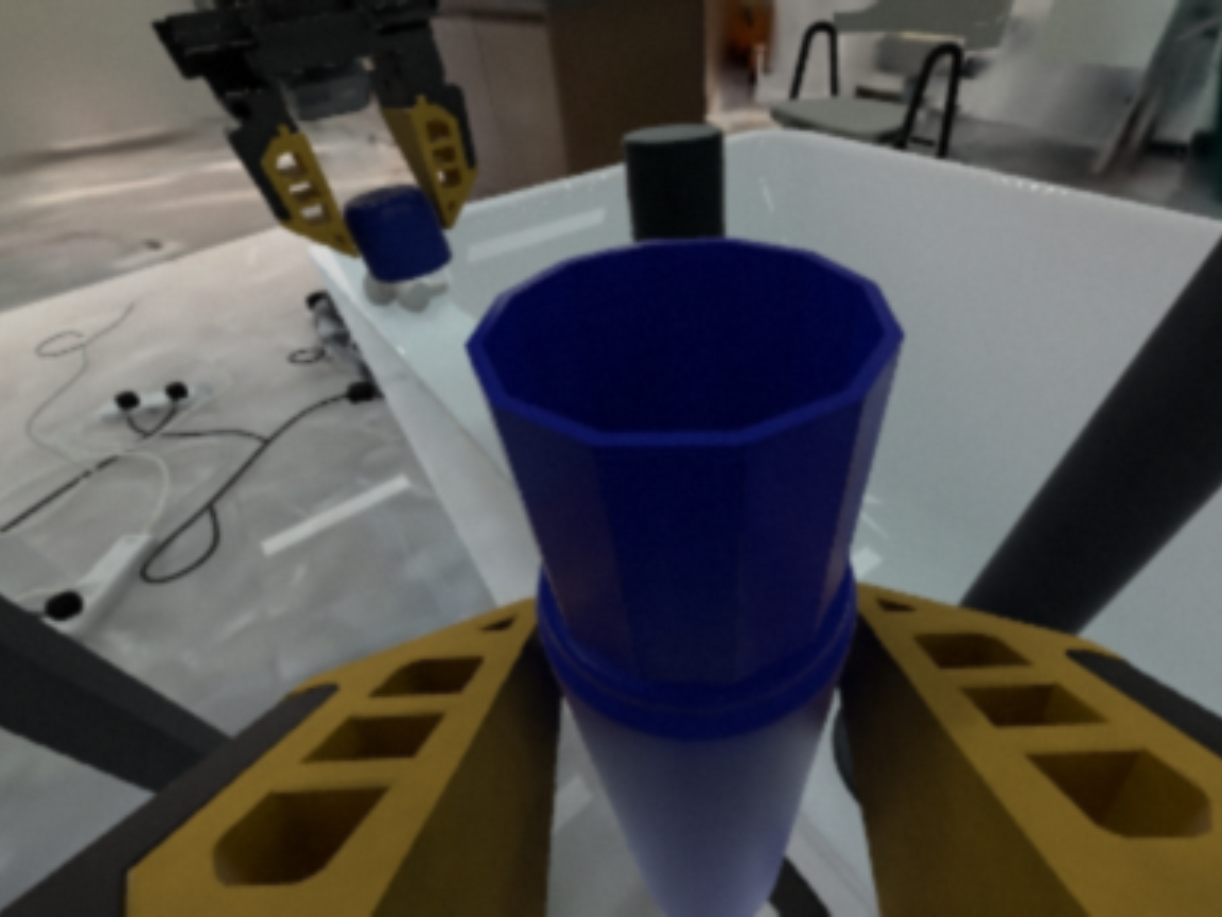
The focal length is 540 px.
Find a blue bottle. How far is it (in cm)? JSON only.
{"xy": [723, 511], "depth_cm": 3.9}
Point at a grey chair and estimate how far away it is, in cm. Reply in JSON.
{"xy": [972, 20], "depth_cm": 143.9}
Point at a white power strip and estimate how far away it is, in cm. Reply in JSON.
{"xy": [81, 606], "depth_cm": 86.9}
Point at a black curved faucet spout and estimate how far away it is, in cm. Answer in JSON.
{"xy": [1188, 399], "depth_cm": 9.3}
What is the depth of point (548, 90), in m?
1.284
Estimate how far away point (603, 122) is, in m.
1.373
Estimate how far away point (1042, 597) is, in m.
0.122
